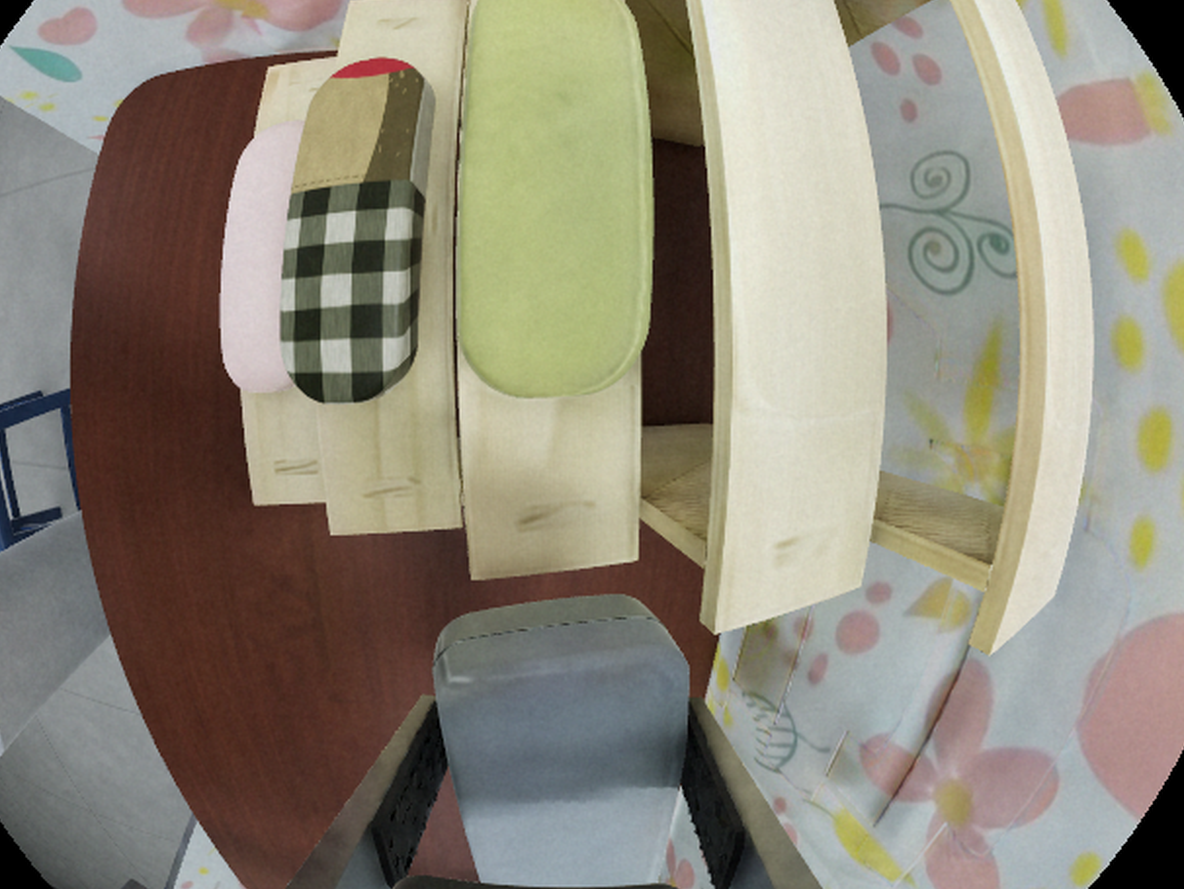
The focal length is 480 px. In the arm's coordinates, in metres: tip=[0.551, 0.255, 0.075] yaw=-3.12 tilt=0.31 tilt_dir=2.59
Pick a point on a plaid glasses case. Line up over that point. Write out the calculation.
Plaid glasses case: at (323, 350)
Going straight down, the gripper lands at: (549, 707)
Error right in the image ≈ -0.073 m
Error up in the image ≈ 0.106 m
Image right, in the arm's axes = (cos(yaw), sin(yaw)) = (cos(-3.12), sin(-3.12)) = (-1.000, -0.022)
Image up, in the arm's axes = (-sin(yaw), cos(yaw)) = (0.022, -1.000)
Move = error right · image right + error up · image up = -0.073 · (-1.000, -0.022) + 0.106 · (0.022, -1.000) = (0.075, -0.104) m
Goal = tip + move = (0.551, 0.255) + (0.075, -0.104) = (0.626, 0.151) m
Distance to move = √(0.075² + (-0.104)²) = 0.128 m
Lined up already (within 0.02 m)? 0.128 ≥ 0.02, so no
